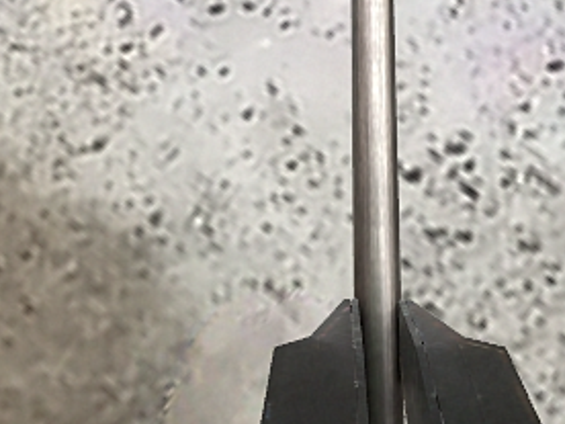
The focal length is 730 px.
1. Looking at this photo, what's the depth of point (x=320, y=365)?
approx. 95 mm
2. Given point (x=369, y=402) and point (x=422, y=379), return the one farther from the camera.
point (x=369, y=402)
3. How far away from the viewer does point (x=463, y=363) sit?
approx. 94 mm
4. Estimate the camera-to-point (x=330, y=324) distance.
approx. 113 mm
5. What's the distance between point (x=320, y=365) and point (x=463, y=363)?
approx. 19 mm
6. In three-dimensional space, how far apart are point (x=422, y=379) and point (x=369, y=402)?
approx. 34 mm
